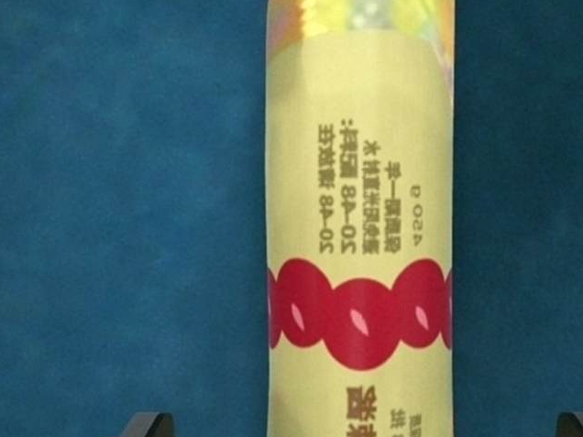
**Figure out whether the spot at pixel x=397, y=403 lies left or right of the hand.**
Right.

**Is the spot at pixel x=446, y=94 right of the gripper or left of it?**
Right.

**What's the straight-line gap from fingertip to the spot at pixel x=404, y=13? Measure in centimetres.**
Approximately 11.3 cm.

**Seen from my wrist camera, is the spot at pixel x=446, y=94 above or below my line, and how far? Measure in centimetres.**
Up 7.7 cm.

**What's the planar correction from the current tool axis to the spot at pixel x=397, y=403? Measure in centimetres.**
Right 1.1 cm; down 1.2 cm.

